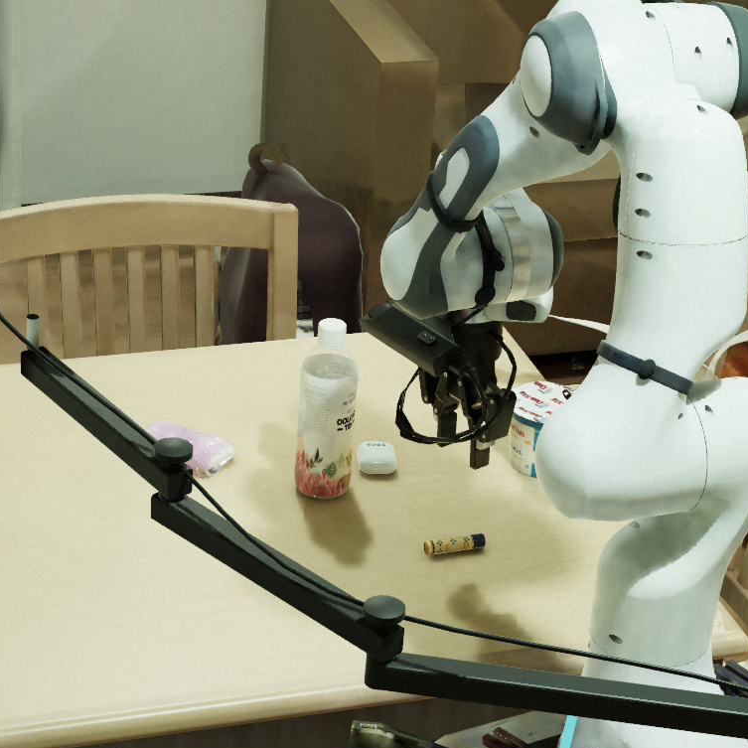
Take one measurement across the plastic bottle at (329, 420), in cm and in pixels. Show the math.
Physical size ≈ 6.4 cm
Edges: (298, 419), (354, 422)
Size in the image = √((354 - 298)² + (422 - 419)²) = 56 px
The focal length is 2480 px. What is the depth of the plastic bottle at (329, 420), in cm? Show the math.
Depth = focal length × physical size / size in the image = 2480 × 6.4 / 56 = 283.4 cm
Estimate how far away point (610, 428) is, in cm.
207.5
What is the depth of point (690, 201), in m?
2.025
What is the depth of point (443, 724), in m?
2.613
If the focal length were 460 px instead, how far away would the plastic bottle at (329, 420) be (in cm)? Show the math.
Depth = focal length × physical size / size in the image = 460 × 6.4 / 56 = 52.6 cm
